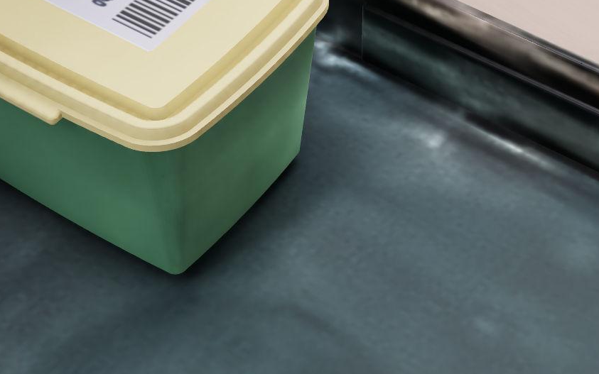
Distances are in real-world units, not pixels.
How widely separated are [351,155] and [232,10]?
70 millimetres

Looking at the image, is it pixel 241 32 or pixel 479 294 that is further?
pixel 479 294

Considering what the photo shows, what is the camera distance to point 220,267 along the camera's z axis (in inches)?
14.06

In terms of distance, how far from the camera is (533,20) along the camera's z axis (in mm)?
427

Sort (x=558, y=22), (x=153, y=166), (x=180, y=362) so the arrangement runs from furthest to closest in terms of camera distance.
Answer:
(x=558, y=22), (x=180, y=362), (x=153, y=166)

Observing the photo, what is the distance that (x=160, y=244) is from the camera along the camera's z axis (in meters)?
0.341

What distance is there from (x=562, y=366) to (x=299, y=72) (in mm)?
97

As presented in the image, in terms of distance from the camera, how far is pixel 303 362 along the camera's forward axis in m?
0.337

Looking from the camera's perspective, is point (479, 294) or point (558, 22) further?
point (558, 22)

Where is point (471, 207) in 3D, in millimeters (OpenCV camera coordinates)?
(46, 6, 369)

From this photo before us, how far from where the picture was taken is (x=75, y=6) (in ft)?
1.085

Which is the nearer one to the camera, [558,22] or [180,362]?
[180,362]

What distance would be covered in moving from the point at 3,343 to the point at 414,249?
107 mm

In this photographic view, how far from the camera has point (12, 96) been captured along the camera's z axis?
1.035ft

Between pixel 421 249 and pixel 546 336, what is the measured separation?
1.59 inches

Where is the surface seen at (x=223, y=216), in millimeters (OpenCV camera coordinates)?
(-19, 8, 352)

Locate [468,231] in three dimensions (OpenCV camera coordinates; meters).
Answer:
(0.045, 0.012, 0.364)

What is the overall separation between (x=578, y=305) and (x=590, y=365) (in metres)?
0.018

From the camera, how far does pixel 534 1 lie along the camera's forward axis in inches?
17.06

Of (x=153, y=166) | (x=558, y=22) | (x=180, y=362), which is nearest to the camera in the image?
(x=153, y=166)

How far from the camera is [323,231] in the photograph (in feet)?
1.197

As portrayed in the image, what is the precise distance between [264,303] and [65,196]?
57mm

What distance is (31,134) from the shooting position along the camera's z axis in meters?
0.337
